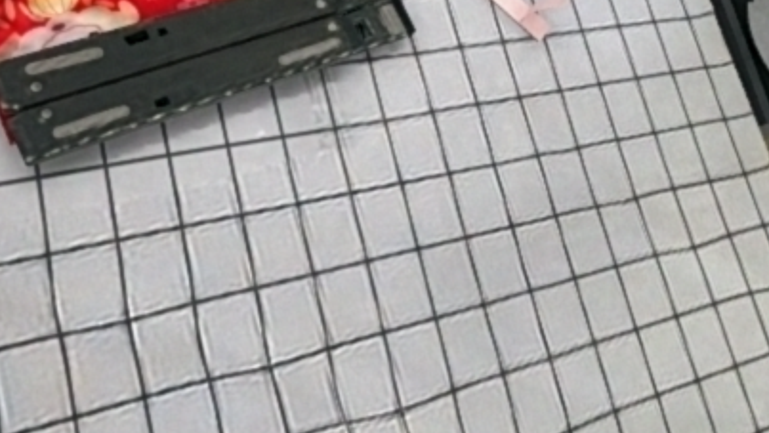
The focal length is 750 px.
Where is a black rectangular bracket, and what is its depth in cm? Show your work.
Pixel: (258, 42)
Edges: (187, 8), (218, 102)
Size in pixels = √((218 − 187)² + (102 − 8)²) = 99 px
Actual size ≈ 6.5 cm
Distance = focal length × actual size / size in pixels = 750 × 6.5 / 99 = 49.2 cm
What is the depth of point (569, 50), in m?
0.608
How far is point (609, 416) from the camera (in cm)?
52.4
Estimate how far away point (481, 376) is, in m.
0.502
